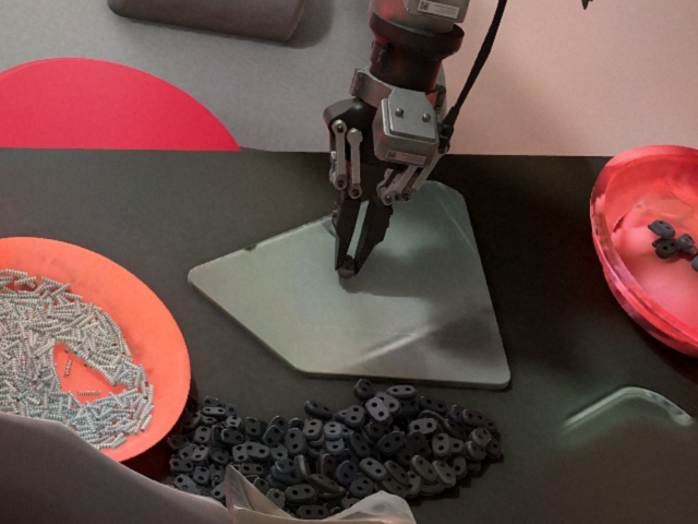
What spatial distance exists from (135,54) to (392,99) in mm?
784

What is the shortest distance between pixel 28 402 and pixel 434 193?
422 mm

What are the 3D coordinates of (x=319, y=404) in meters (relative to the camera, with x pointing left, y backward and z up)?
(0.021, -1.778, -0.100)

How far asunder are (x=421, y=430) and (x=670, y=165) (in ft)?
1.29

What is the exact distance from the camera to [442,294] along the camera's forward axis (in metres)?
1.91

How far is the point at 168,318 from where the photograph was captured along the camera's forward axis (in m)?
1.77

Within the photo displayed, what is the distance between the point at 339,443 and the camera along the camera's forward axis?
1757 mm

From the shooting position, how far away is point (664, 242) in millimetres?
2010

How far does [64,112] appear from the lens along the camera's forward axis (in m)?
2.24

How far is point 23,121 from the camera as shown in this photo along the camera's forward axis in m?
2.21

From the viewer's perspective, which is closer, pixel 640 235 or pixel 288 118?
pixel 640 235

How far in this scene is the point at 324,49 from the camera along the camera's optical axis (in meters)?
2.62

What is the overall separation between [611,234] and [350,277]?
250mm

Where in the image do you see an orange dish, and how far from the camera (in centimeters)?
(130,295), 178.3 centimeters

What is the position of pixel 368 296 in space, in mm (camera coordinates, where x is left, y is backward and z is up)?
(-14, -1882, -26)

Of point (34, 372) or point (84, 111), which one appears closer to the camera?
point (34, 372)

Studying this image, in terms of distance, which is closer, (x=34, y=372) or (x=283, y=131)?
(x=34, y=372)

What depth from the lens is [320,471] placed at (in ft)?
5.70
